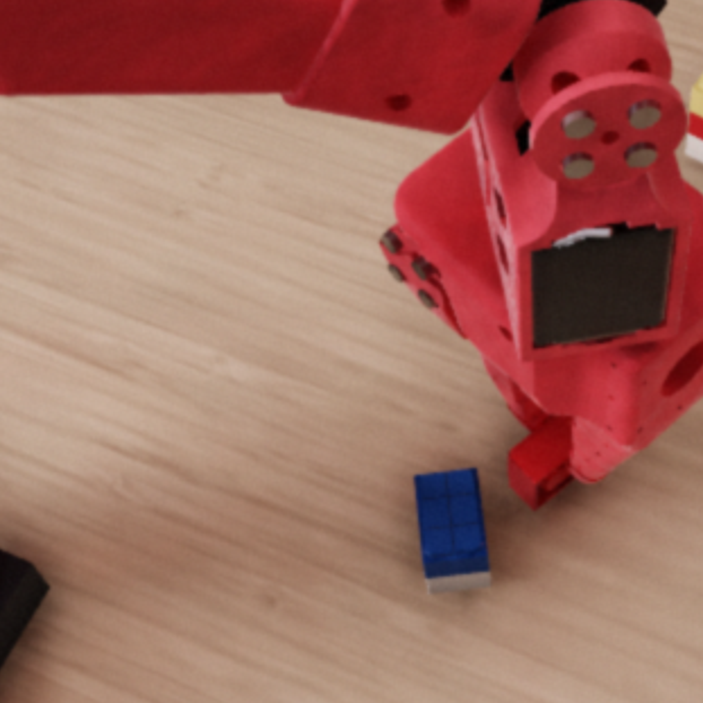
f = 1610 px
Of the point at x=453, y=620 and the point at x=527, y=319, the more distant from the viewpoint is the point at x=453, y=620.
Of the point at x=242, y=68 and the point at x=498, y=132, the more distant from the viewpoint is the point at x=498, y=132.
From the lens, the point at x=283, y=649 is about 39 cm away.
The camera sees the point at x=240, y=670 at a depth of 39 cm.
